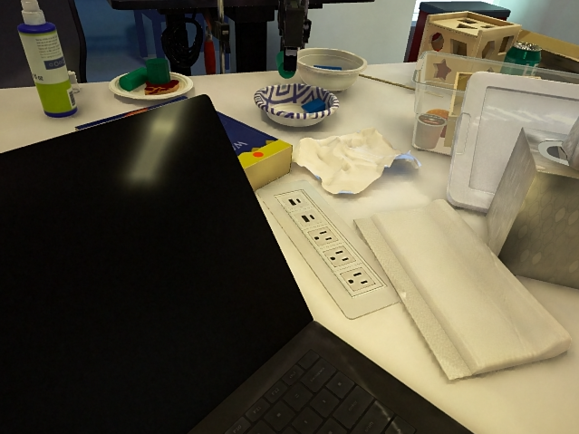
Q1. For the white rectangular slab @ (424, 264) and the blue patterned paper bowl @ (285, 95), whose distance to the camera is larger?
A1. The blue patterned paper bowl, I'd say.

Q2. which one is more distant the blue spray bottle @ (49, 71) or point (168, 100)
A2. That would be point (168, 100).

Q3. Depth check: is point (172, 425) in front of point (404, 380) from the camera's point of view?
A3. yes

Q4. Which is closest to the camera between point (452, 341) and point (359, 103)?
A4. The closer one is point (452, 341).

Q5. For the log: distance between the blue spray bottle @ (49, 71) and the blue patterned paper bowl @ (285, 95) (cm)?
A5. 38.8 centimeters

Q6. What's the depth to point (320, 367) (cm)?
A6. Maybe 34.7 centimeters.

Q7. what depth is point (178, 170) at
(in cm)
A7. The depth is 32.6 centimeters.

